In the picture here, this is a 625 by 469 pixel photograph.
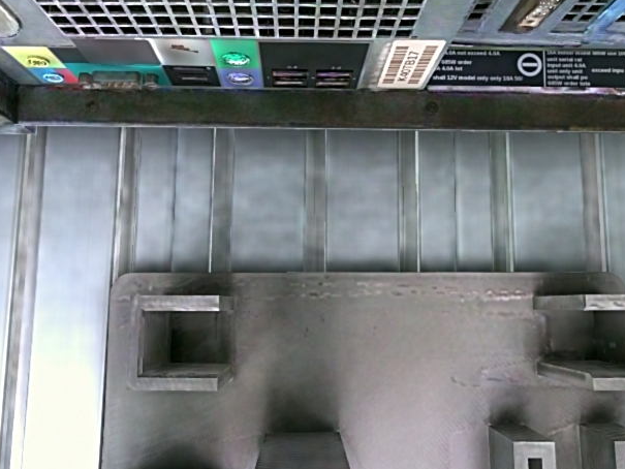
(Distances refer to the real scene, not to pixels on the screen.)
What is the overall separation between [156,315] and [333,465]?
0.257 ft

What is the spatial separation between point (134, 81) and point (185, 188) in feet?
0.16

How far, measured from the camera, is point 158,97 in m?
0.21

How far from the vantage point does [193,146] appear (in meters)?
0.23

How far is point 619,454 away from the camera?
18.8cm

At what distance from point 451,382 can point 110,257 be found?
0.485 feet

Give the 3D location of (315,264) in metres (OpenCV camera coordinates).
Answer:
(0.001, 0.013, 0.238)

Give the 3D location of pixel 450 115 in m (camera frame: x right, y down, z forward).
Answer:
(0.055, -0.047, 0.214)

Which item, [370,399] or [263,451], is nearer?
[263,451]

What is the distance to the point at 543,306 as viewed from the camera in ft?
0.68

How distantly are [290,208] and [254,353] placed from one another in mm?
62

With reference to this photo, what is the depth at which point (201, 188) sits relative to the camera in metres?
0.23

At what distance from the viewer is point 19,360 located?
22.9 cm

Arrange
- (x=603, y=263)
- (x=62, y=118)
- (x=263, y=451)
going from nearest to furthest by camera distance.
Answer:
1. (x=263, y=451)
2. (x=62, y=118)
3. (x=603, y=263)

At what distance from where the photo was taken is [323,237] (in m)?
0.24

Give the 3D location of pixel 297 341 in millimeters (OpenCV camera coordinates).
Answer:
(-6, 42, 213)

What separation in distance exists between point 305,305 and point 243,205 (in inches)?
1.98

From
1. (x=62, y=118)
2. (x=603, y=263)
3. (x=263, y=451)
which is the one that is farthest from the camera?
(x=603, y=263)

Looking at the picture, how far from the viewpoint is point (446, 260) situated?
0.748 ft

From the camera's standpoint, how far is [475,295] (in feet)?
0.71

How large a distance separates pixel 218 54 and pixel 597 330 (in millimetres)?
179

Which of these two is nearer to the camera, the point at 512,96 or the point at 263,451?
the point at 263,451

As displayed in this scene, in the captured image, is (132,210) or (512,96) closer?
(512,96)
